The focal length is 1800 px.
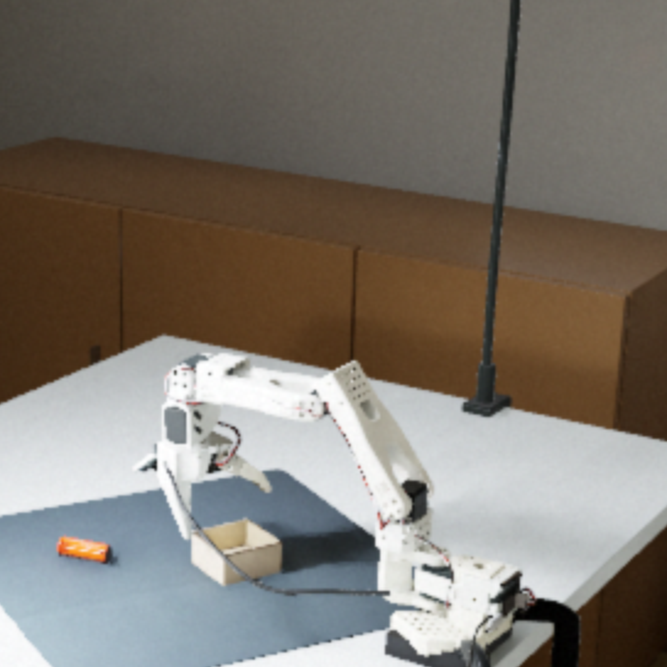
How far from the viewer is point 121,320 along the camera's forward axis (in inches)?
126.48

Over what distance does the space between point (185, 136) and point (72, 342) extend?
54.3cm

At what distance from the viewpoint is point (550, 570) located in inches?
70.15

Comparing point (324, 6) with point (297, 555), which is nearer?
point (297, 555)

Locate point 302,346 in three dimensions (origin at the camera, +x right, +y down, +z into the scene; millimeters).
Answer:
(-51, 23, 3029)

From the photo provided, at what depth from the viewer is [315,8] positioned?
11.073 feet

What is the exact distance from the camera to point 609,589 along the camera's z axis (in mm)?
2904

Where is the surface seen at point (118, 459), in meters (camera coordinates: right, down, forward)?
(-0.243, 0.143, 2.031)

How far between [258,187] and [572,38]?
0.63m

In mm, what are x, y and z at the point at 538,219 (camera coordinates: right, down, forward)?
(357, -198, 3155)

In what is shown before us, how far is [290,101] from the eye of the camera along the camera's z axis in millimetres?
3450

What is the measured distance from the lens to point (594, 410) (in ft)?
9.15

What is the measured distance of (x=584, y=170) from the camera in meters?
3.19

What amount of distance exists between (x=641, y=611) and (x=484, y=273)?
696mm

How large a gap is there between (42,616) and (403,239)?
4.801ft

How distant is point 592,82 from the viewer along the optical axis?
314.1 centimetres

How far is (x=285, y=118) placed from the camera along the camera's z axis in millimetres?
3465

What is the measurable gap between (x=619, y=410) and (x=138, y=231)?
0.91m

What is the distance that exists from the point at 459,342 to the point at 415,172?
1.874 feet
